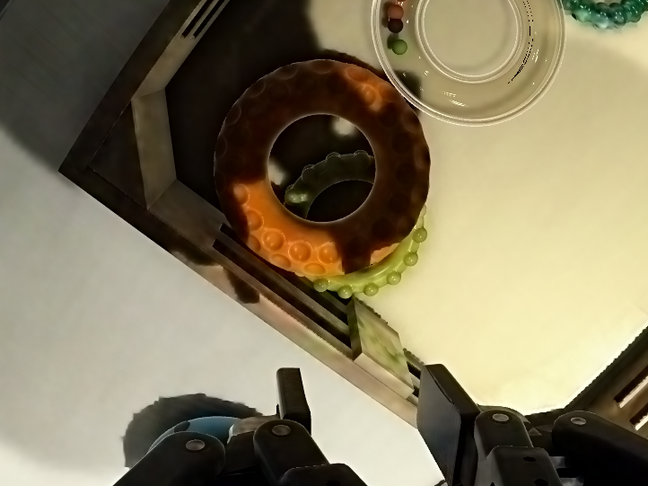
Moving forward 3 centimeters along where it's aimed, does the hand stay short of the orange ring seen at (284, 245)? yes
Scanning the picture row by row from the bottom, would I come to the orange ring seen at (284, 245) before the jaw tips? no
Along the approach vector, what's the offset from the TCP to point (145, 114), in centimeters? roughly 6.3 centimeters
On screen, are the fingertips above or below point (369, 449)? above
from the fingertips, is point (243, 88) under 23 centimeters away yes
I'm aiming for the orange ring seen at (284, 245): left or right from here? left
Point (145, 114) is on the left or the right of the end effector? left
